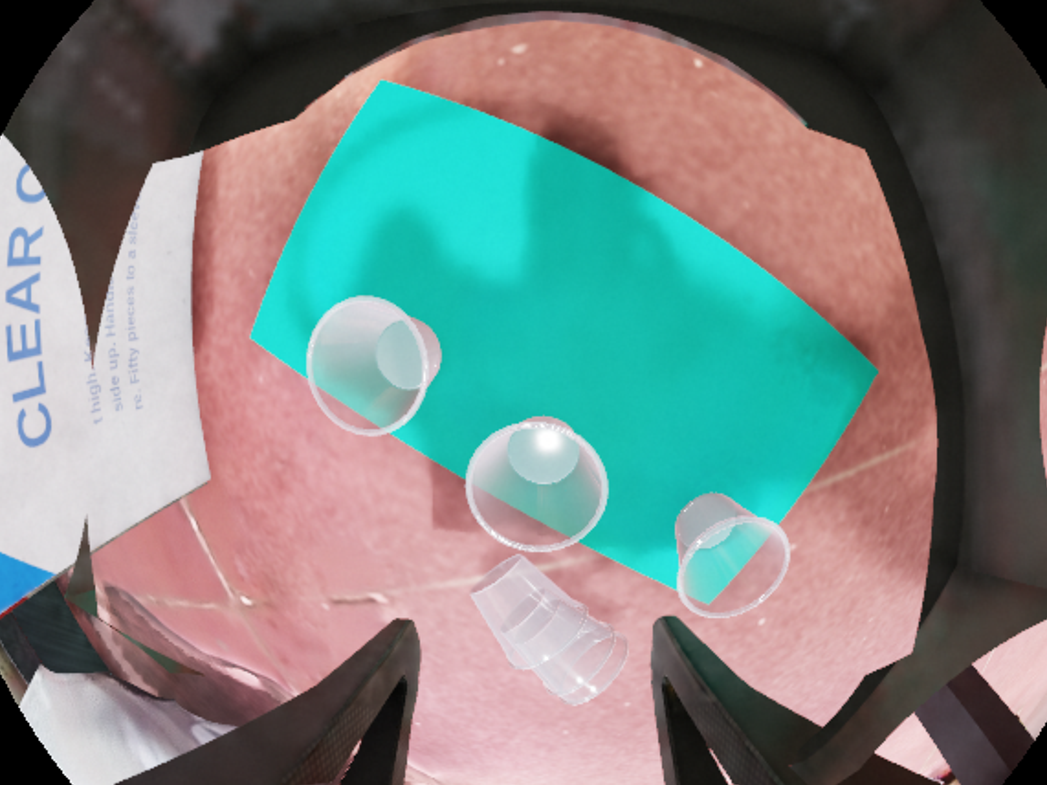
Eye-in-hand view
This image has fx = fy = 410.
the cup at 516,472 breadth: 41 millimeters.
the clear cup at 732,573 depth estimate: 138 millimeters.
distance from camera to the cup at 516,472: 153 millimeters.
